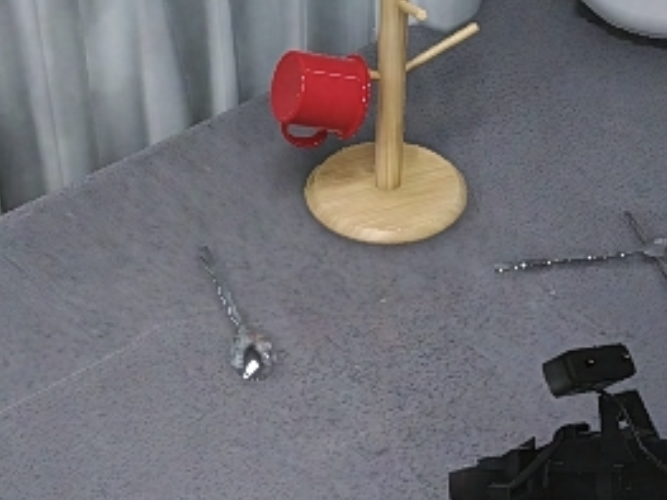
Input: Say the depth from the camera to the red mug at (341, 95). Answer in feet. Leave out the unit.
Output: 4.7
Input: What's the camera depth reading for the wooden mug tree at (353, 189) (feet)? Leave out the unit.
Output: 5.1
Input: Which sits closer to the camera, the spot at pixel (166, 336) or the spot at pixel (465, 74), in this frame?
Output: spot at pixel (166, 336)
